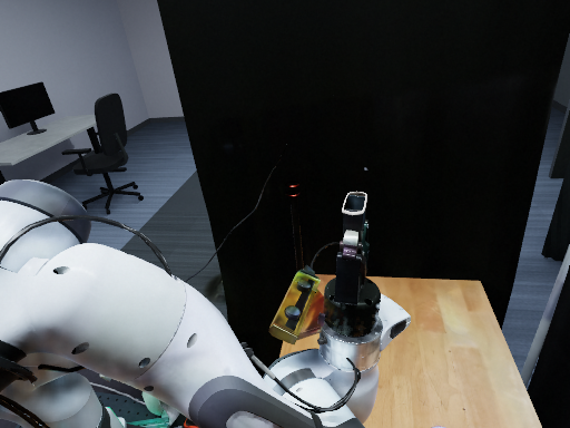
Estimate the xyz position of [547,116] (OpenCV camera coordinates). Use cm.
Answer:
(71.7, -26.7, 100.9)

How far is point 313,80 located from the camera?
39.91 inches

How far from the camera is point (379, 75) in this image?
97.6 centimetres

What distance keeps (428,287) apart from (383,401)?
44.3cm

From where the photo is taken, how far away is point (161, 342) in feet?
1.083

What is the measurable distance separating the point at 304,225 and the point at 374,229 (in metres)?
0.232

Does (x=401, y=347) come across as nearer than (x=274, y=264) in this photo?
Yes

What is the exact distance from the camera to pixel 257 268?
135.3cm

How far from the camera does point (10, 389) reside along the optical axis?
1.815 ft

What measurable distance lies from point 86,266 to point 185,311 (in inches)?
3.84

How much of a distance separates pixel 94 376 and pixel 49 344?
867 millimetres

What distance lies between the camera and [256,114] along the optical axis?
3.535 ft

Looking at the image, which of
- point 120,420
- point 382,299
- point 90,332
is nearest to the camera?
point 90,332

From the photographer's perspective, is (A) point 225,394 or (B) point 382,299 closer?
(A) point 225,394

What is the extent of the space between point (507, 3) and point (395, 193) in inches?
21.25

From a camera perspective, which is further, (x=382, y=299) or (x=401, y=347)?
(x=401, y=347)

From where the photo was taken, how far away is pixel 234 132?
1.104m

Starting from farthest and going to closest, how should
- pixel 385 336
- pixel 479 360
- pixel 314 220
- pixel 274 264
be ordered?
pixel 274 264 → pixel 314 220 → pixel 479 360 → pixel 385 336

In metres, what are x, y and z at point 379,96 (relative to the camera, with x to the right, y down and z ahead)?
(0.256, -0.319, 1.002)

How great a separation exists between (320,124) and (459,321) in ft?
2.266

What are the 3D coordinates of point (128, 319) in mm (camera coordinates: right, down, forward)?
(-133, 89, 312)

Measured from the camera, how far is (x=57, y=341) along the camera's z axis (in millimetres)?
299

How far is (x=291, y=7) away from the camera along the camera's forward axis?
0.930 metres
